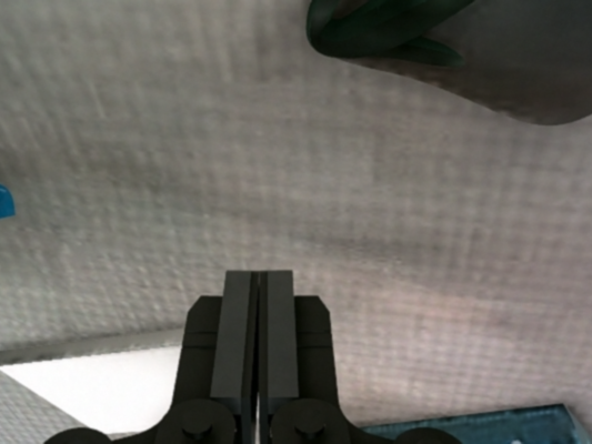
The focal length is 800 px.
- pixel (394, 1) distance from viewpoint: 21.1 centimeters
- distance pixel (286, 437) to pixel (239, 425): 1.1 centimeters
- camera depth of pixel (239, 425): 13.0 centimeters
